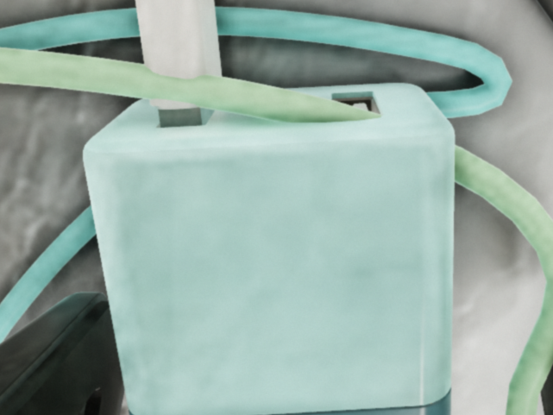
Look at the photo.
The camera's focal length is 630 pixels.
[request] From where this photo was taken, how far away is the spot at (413,111), in mm? Just the number.
[reply] 69
[request] Is the green cable located at (210,85) more distant from the camera than 90 mm?
[reply] no
[request] From where this photo was taken, how far away is the spot at (344,9), in mm? Just the number.
[reply] 83
[request] How far does the camera sit from the teal plug located at (279,324), in mm? Just the number.
[reply] 71
[request] Need depth of the spot at (461,239) from the camera. Measure in mm. Just the number.
[reply] 95
